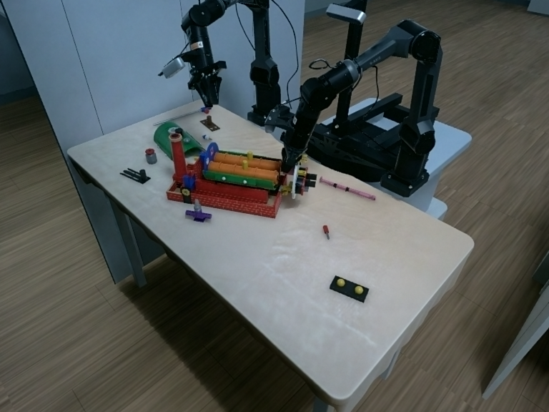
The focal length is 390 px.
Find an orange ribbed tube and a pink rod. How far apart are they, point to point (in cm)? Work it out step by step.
Orange ribbed tube: pixel (265, 175), depth ≈ 104.8 cm
Pink rod: pixel (353, 190), depth ≈ 117.0 cm
Offset across the image ≈ 26.6 cm
Depth offset = 117.0 - 104.8 = 12.2 cm
Straight-line distance = sqrt(offset across the image^2 + depth offset^2) = sqrt(26.6^2 + 12.2^2) = 29.3 cm
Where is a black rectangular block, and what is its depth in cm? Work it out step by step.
Pixel: (344, 290)
Edges: (331, 282), (366, 295)
Apparent size = sqrt((366 - 331)^2 + (295 - 282)^2) = 37 px
Actual size ≈ 8.4 cm
Depth = focal length * actual size / apparent size = 390 * 8.4 / 37 = 88.5 cm
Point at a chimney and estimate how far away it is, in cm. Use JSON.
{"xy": [179, 162], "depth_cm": 112.1}
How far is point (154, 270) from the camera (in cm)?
189.3
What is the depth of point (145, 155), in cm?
126.8
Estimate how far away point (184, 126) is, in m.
1.475
